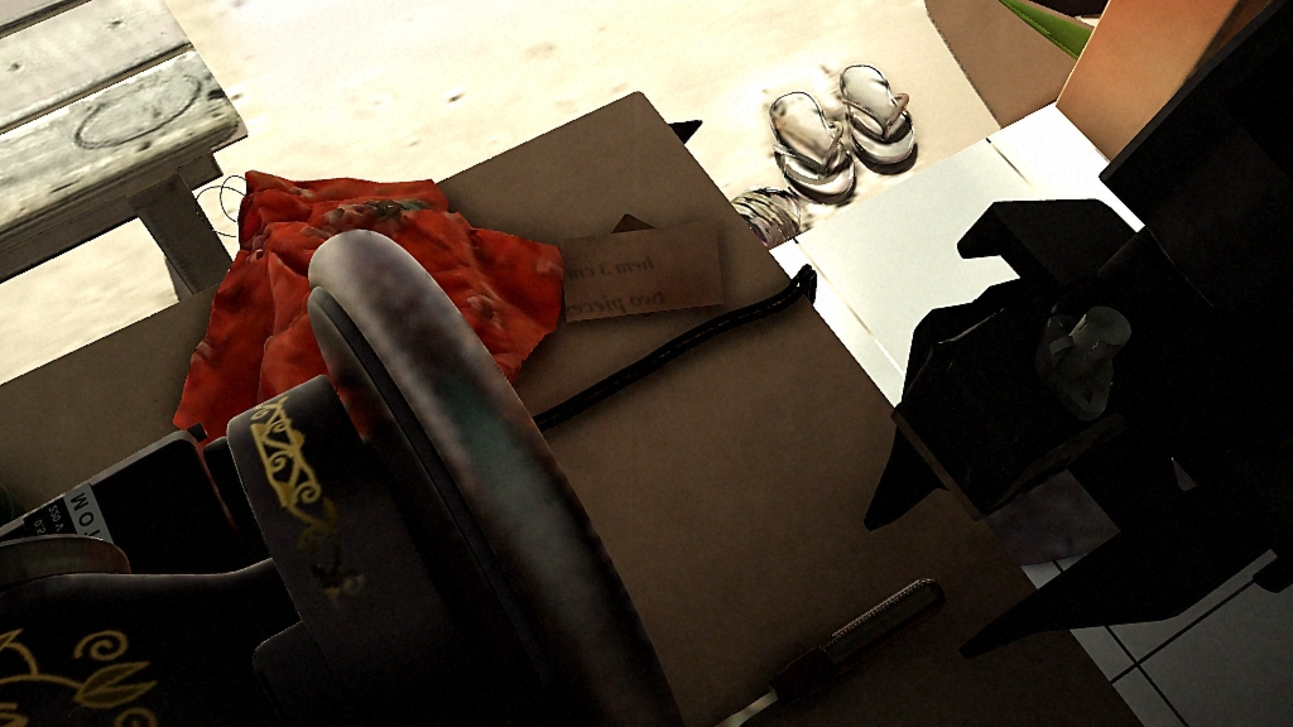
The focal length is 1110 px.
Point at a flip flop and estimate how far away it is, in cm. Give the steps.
Pixel: (808, 178)
Endpoints: (780, 155), (842, 136)
Apparent size = √((842 - 780)² + (155 - 136)²) = 65 px
Physical size ≈ 8.7 cm
Depth = focal length × physical size / apparent size = 1110 × 8.7 / 65 = 148.6 cm
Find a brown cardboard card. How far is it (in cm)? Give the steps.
Pixel: (625, 261)
Endpoints: (563, 279), (719, 261)
Apparent size = √((719 - 563)² + (279 - 261)²) = 157 px
Physical size ≈ 6.0 cm
Depth = focal length × physical size / apparent size = 1110 × 6.0 / 157 = 42.4 cm
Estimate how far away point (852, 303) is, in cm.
129.5
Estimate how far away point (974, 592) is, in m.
0.37
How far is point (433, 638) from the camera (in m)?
0.17
